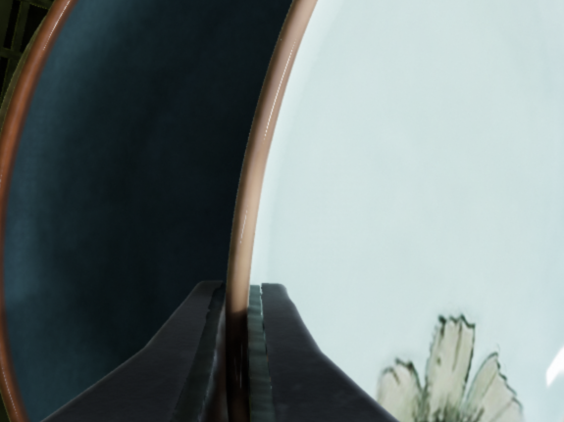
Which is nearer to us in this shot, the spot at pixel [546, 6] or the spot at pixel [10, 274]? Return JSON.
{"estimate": "spot at pixel [10, 274]"}
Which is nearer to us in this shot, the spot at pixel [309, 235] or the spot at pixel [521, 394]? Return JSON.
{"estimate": "spot at pixel [309, 235]"}
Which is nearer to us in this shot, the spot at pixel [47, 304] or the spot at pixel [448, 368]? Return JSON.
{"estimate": "spot at pixel [47, 304]"}
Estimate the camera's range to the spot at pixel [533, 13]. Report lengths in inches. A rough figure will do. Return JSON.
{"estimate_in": 10}
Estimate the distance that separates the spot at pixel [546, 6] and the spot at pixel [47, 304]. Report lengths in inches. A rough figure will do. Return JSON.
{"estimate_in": 7}
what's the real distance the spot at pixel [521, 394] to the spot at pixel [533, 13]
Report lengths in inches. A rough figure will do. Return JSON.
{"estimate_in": 5}
